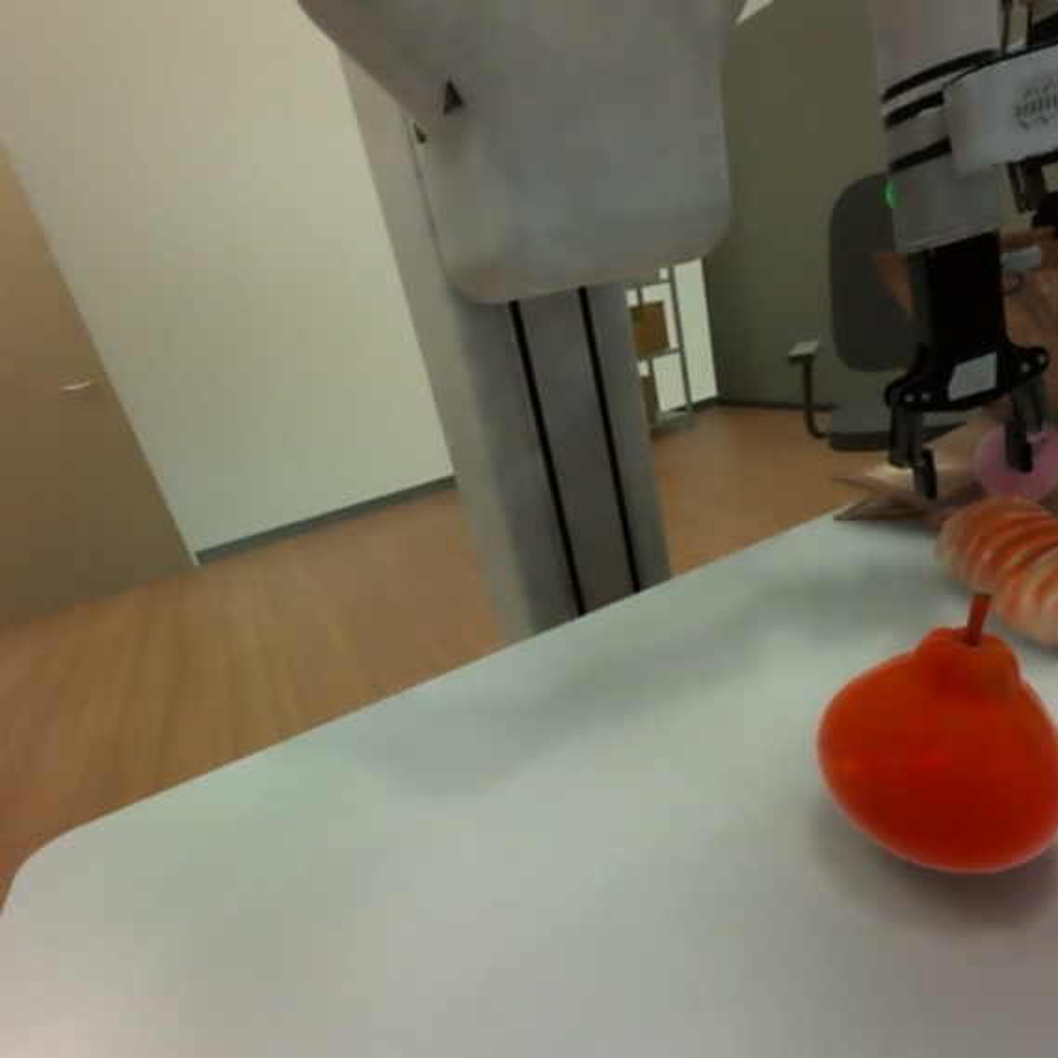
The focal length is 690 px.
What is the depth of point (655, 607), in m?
0.52
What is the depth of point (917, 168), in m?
0.37
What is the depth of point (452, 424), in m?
0.76
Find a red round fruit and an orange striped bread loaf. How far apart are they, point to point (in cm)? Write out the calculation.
Red round fruit: pixel (954, 757), depth ≈ 22.8 cm
Orange striped bread loaf: pixel (1012, 545), depth ≈ 40.0 cm
Offset in the image plane ≈ 14.8 cm
Depth offset = 40.0 - 22.8 = 17.2 cm
Straight-line distance = √(offset in the image plane² + depth offset²) = √(14.8² + 17.2²) = 22.7 cm
